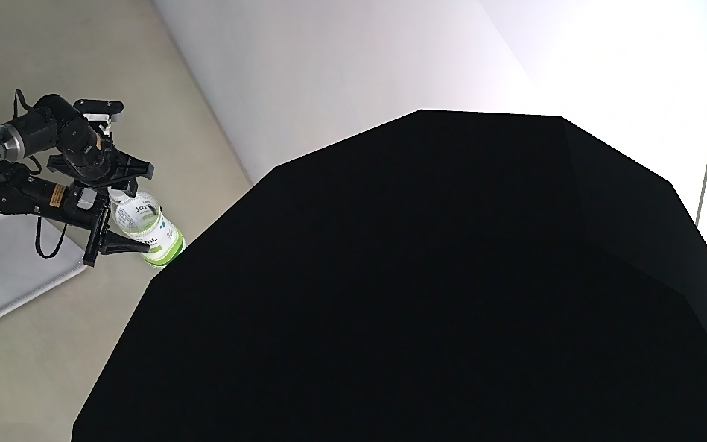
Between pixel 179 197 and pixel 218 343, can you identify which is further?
pixel 179 197

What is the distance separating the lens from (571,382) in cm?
274.1

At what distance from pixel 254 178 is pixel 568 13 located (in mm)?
1394

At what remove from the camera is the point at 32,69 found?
4963 millimetres

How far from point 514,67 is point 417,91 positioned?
35.8 centimetres

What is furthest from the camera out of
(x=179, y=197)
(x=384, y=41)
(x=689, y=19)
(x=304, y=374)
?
(x=179, y=197)

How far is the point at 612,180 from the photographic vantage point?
9.317ft

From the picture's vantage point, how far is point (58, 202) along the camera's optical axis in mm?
4506

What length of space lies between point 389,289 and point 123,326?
186.5 cm

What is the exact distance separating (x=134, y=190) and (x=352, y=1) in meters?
0.480

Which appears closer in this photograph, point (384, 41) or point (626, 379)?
point (626, 379)

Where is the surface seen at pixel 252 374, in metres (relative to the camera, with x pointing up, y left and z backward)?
(-0.140, 0.092, -2.699)

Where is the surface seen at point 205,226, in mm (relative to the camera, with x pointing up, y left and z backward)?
(-8, 235, -4701)

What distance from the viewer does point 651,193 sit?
2.880 metres

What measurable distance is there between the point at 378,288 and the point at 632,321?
0.262m

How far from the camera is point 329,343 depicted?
8.834 feet

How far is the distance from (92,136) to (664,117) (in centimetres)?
122.6

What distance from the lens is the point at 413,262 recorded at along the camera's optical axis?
2699mm

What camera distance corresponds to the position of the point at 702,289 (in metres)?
2.903

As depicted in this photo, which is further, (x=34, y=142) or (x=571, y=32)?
(x=34, y=142)

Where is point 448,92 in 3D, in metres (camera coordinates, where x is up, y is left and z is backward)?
(0.168, -0.125, -3.867)

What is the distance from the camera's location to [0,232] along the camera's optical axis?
15.262ft

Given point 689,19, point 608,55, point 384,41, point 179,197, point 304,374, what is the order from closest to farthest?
point 304,374, point 689,19, point 608,55, point 384,41, point 179,197
